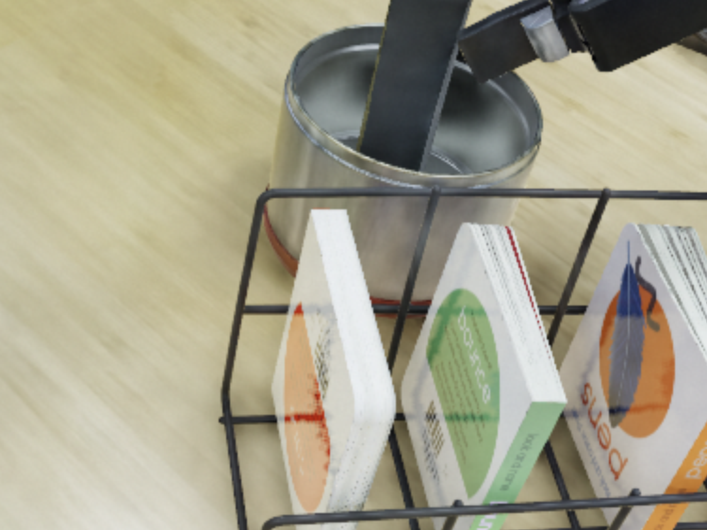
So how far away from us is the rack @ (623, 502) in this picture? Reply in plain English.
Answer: Somewhere near 16.3 inches.
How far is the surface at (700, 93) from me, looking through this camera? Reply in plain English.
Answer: 28.9 inches or so.
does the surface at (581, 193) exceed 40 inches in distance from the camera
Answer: No
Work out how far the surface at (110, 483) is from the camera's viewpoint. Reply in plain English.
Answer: About 17.5 inches.
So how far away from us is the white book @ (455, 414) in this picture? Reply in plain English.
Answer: It's about 17.2 inches away.
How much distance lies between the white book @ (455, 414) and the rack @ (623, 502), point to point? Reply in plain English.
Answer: About 2.6 inches.
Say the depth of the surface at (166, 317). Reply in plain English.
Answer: The surface at (166, 317) sits about 20.1 inches away.
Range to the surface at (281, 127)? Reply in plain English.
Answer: I'd estimate 20.3 inches.
